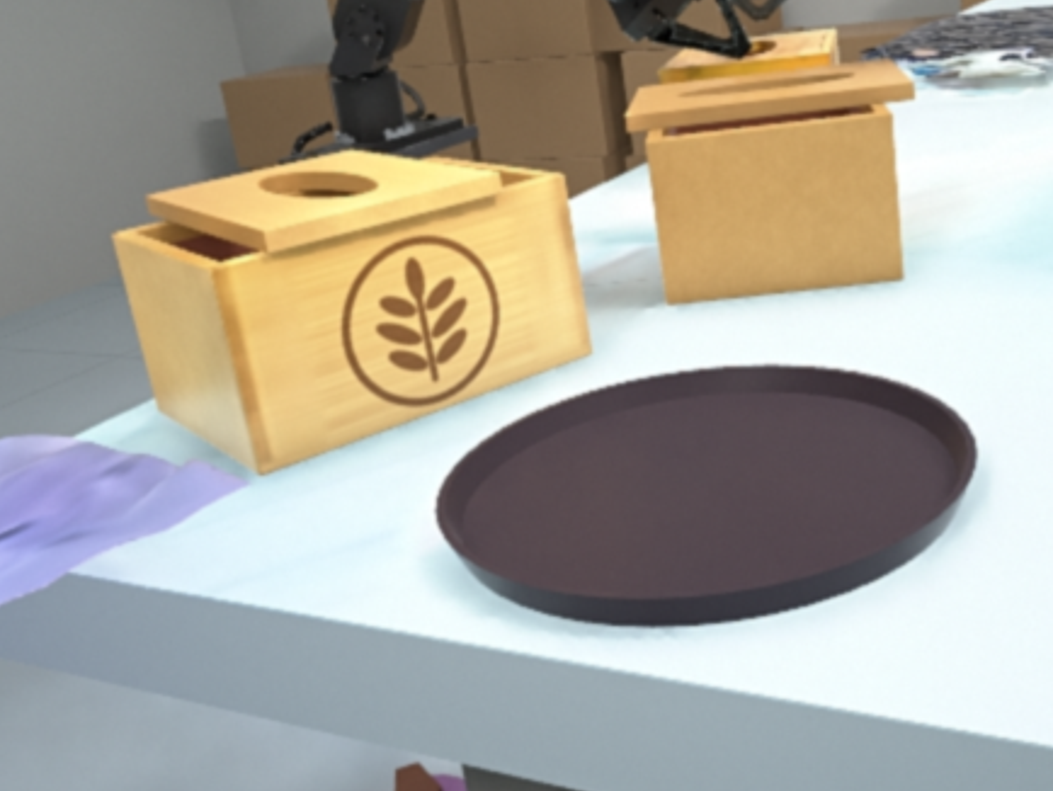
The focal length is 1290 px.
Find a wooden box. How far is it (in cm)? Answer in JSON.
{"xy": [508, 280], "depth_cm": 55.2}
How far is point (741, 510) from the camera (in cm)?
41.3
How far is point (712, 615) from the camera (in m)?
0.35
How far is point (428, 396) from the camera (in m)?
0.54
